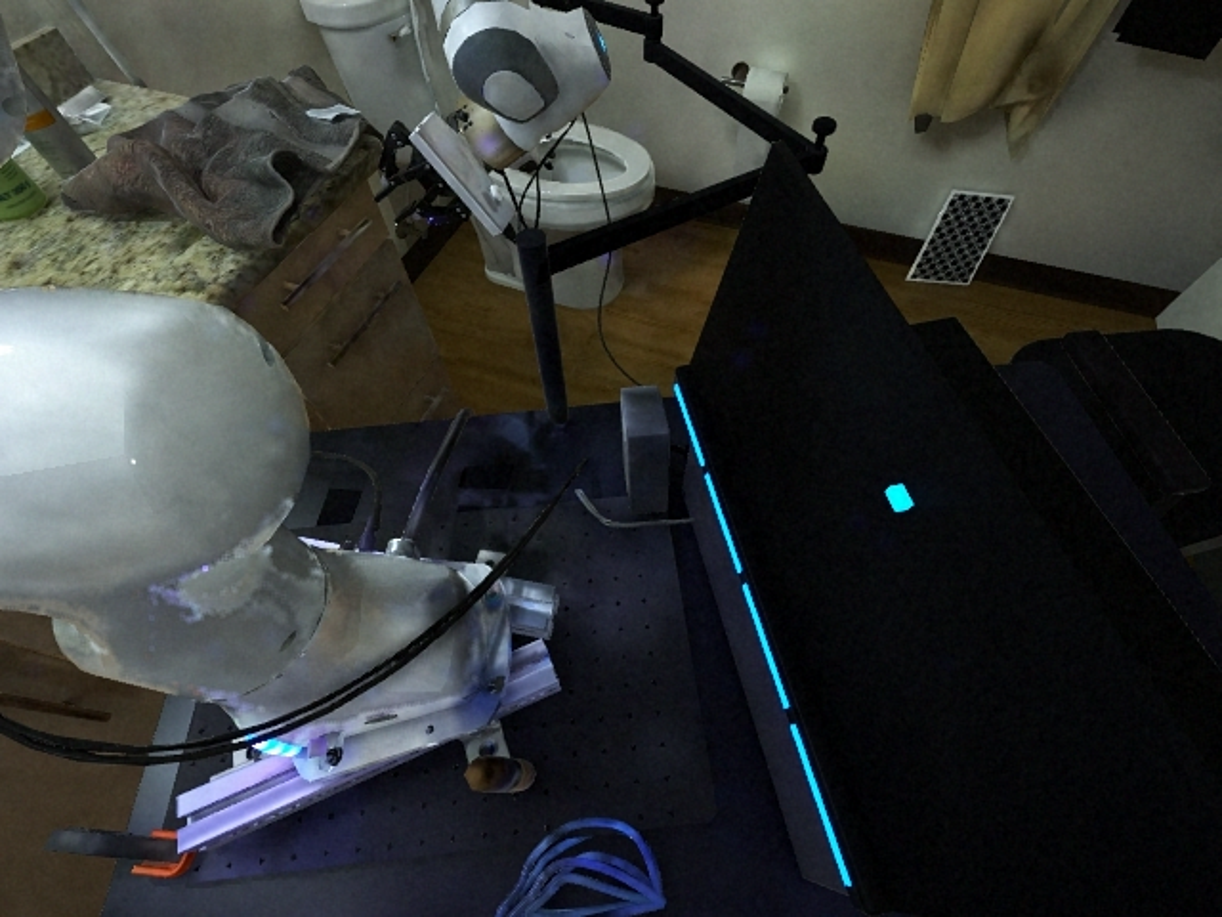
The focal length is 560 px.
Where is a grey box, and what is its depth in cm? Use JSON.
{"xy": [652, 455], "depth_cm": 53.6}
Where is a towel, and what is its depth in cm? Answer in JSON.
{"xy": [254, 180], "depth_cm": 69.5}
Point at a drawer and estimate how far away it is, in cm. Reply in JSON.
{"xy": [388, 321], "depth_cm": 100.4}
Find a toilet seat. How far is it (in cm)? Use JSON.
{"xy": [638, 174], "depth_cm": 144.3}
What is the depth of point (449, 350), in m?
1.713
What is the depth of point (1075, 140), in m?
1.432
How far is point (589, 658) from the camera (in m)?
0.525
